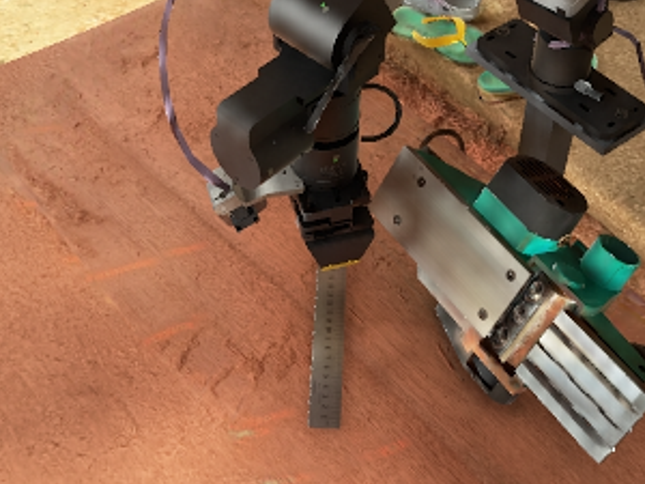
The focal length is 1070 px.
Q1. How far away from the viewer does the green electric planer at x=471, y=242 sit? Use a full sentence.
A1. From the lens, the green electric planer at x=471, y=242 is about 915 mm away.

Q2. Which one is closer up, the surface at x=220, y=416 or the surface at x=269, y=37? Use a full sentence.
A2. Between the surface at x=220, y=416 and the surface at x=269, y=37, the one that comes first in depth is the surface at x=220, y=416.

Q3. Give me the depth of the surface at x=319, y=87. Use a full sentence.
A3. The depth at the surface at x=319, y=87 is 795 mm.

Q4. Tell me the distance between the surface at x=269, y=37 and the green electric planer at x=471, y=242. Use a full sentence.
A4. The segment joining the surface at x=269, y=37 and the green electric planer at x=471, y=242 has a length of 456 mm.

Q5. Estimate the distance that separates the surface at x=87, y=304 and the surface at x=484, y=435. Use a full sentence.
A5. A straight line from the surface at x=87, y=304 to the surface at x=484, y=435 would be 377 mm long.

